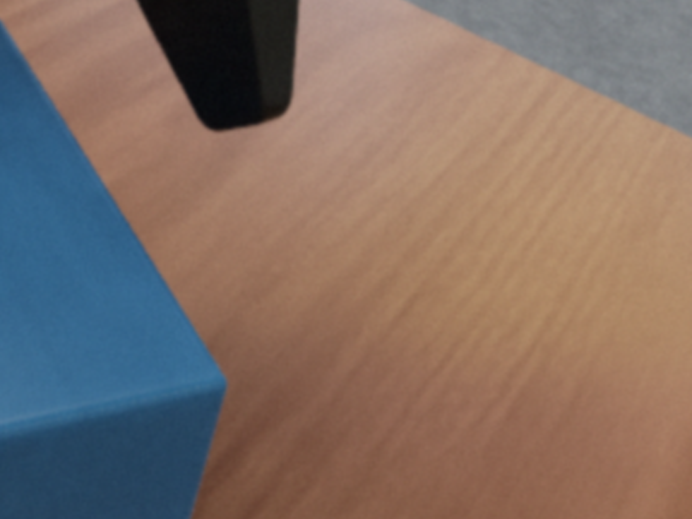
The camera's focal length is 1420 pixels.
- what is distance of pixel <525, 193> to the camera
- 290 mm
- i need the depth for pixel <633, 433>
- 240 mm
- What's the distance from my viewpoint to pixel <392, 227>?
- 270 mm
- Given pixel <291, 181> and pixel <318, 484>, return the one farther from the camera.
- pixel <291, 181>
- Guess how far pixel <474, 327> is from the lens.
- 252 mm
- Under 100 mm from the camera, pixel <44, 3>? Return a boolean.
- false
